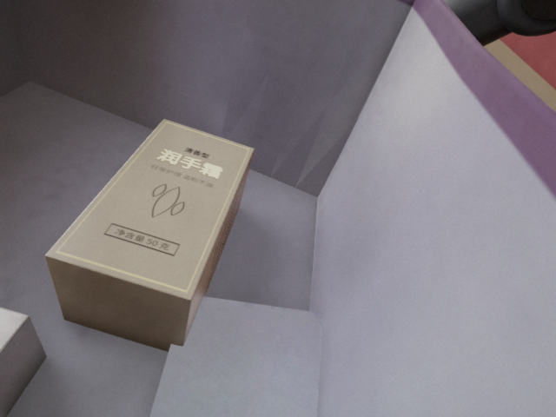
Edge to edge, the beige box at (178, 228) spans five centimetres.
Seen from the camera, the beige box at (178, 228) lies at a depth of fourteen centimetres.
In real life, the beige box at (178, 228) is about ten centimetres long.
